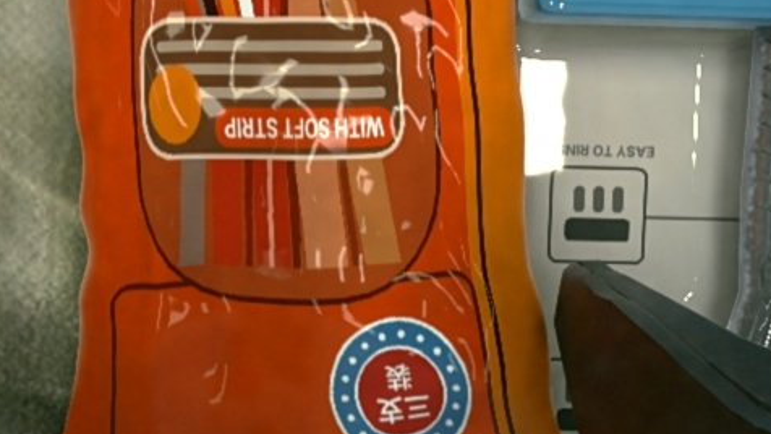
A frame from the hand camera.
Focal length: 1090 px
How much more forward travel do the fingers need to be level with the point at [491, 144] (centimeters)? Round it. Approximately 1 centimeter.
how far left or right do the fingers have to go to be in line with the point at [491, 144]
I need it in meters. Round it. For the point at [491, 144]: 0.03 meters right.
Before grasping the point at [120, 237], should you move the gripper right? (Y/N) N
